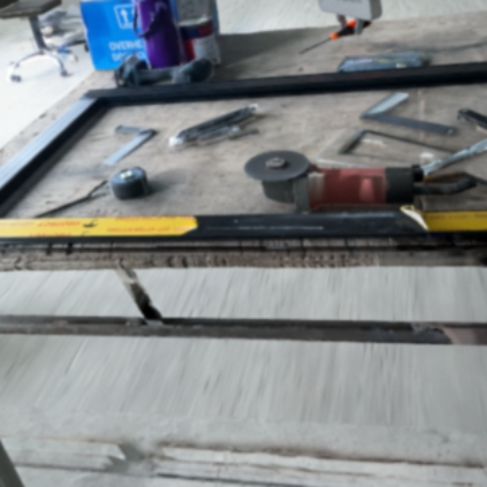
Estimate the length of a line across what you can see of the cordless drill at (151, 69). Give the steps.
Physical span ≈ 24.6 cm
Opposite edges: (116, 69), (213, 69)
Span in the image = 213 - 116 = 97 px
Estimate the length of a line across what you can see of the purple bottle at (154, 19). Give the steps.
Physical span ≈ 10.7 cm
Opposite edges: (133, 23), (174, 17)
Span in the image = √((174 - 133)² + (23 - 17)²) = 41 px
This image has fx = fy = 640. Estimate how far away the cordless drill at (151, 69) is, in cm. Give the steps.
Distance = focal length × physical span / span in the image = 640 × 24.6 / 97 = 162.3 cm
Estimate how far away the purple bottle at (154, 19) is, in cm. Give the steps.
Distance = focal length × physical span / span in the image = 640 × 10.7 / 41 = 167.0 cm
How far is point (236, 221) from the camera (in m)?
0.932
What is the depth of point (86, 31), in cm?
181.1
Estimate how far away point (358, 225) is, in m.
0.873
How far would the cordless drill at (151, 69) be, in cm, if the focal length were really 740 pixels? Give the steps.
Distance = focal length × physical span / span in the image = 740 × 24.6 / 97 = 187.7 cm
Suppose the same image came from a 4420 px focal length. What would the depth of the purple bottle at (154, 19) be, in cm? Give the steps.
Distance = focal length × physical span / span in the image = 4420 × 10.7 / 41 = 1153.5 cm
